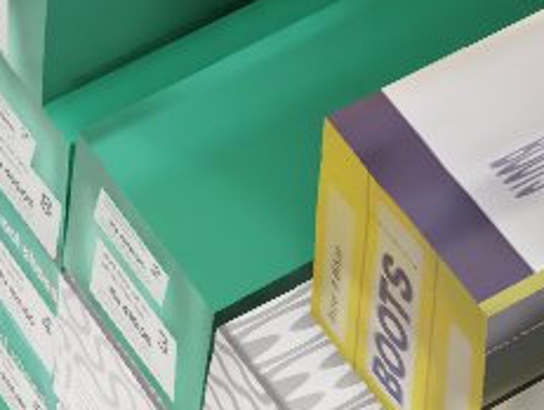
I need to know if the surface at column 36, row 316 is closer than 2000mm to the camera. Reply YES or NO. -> YES
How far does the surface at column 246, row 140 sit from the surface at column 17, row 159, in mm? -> Just about 141mm.
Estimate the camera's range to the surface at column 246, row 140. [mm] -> I'd say 959mm.
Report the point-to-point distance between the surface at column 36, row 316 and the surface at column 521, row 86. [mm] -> Best guess: 390mm.
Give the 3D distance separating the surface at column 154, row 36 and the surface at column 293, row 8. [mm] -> That's roughly 70mm.
